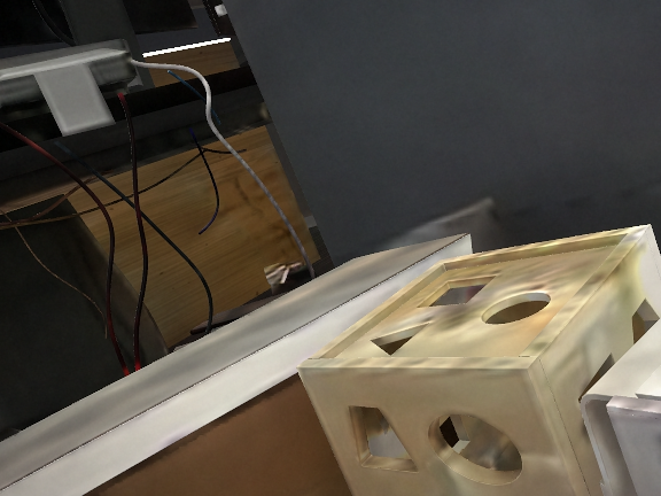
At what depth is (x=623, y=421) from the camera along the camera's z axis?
17.4 cm

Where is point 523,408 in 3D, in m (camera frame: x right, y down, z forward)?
(0.073, 0.061, 0.226)

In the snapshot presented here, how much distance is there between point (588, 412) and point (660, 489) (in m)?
0.03

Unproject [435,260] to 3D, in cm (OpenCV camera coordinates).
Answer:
(7.6, 0.9, 43.5)

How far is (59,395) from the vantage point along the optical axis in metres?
1.42

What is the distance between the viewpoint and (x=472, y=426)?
0.40m

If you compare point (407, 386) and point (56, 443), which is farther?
point (56, 443)

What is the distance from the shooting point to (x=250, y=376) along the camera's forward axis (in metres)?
0.37

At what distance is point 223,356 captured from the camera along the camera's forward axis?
40.7cm

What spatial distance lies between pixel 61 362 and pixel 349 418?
1.31m

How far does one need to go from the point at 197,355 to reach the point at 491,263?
0.23m

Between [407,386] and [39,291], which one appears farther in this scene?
[39,291]

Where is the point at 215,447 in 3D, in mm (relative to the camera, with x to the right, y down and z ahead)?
(-68, 117, 360)

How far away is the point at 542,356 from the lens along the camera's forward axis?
8.86 inches

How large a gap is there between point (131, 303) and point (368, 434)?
1.33 metres

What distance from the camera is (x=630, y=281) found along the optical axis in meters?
0.28

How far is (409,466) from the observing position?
0.29m

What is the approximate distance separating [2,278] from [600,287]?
4.932 feet

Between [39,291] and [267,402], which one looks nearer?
[267,402]

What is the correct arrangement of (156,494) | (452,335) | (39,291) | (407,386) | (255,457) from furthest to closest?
(39,291), (255,457), (156,494), (452,335), (407,386)

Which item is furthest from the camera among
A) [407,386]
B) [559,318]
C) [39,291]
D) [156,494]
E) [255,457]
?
[39,291]

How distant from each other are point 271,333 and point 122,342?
1.22 m

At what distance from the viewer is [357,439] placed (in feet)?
1.03
